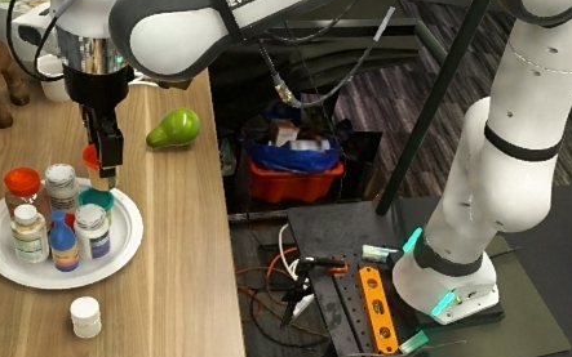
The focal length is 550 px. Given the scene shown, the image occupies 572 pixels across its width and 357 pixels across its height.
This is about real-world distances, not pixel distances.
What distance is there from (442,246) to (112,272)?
0.528 meters

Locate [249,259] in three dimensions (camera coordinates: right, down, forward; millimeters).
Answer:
(-138, 335, 2239)

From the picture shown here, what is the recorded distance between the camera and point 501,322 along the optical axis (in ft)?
3.552

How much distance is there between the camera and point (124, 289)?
0.831m

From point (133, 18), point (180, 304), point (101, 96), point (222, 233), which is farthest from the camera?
point (222, 233)

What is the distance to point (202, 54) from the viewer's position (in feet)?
1.898

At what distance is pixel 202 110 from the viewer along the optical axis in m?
1.158

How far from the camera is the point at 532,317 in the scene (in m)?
1.106

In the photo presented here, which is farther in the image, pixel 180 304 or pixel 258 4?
pixel 180 304

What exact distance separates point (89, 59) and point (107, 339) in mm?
370

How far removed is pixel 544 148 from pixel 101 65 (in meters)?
0.570

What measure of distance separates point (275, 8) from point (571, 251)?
1.073 meters

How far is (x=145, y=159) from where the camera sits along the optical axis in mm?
1030

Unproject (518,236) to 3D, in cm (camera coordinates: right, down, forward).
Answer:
(56.9, 14.3, 129.2)

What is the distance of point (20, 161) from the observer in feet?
3.193

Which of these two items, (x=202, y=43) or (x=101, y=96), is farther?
(x=101, y=96)

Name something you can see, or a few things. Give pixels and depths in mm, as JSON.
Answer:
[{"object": "blue bottle", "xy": [60, 251], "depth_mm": 799}]

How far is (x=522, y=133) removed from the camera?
725 mm
